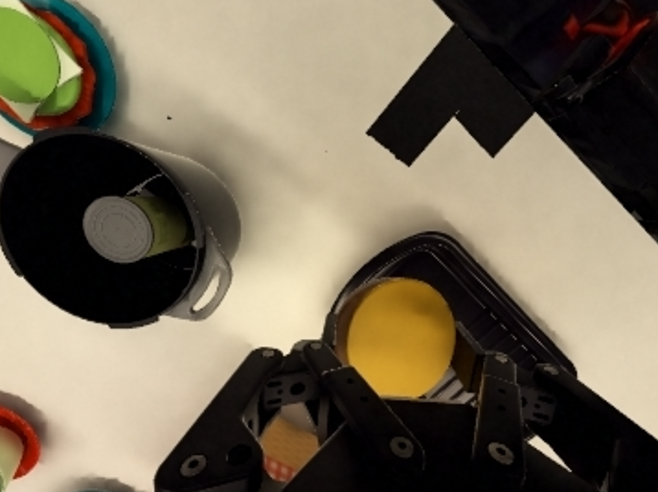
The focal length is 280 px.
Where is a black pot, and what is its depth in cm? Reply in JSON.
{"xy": [59, 195], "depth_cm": 18.6}
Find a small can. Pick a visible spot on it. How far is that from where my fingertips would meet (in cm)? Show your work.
Where the fingertips would meet: at (391, 329), depth ≈ 17.2 cm
Small can: at (131, 215), depth ≈ 18.0 cm
Forward = object depth − fingertip depth = 18.0 − 17.2 = 0.8 cm
Right of the fingertips ≈ -16.6 cm
Down from the fingertips ≈ -7.0 cm
Total distance = √(forward² + right² + down²) = √(0.8² + (-16.6)² + (-7.0)²) = 18.0 cm
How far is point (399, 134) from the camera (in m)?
0.237
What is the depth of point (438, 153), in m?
0.242
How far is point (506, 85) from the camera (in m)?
0.231
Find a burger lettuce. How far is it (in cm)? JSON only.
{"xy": [2, 63], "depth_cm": 18.7}
